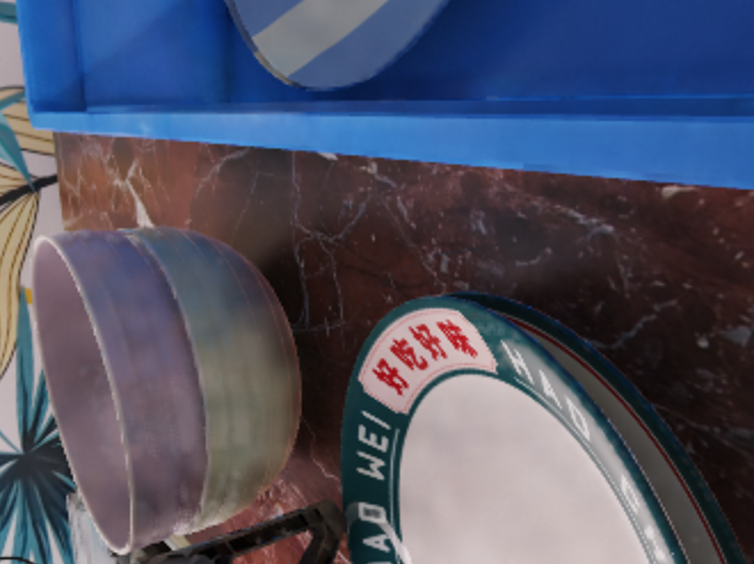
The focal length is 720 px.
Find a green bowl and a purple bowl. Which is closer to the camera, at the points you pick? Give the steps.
Green bowl: at (259, 334), depth ≈ 31.7 cm
Purple bowl: at (147, 389), depth ≈ 28.3 cm
Compare the depths: 28.3 < 31.7
Closer: purple bowl
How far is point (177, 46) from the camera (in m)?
0.360
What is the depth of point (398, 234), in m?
0.288
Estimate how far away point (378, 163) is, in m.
0.291
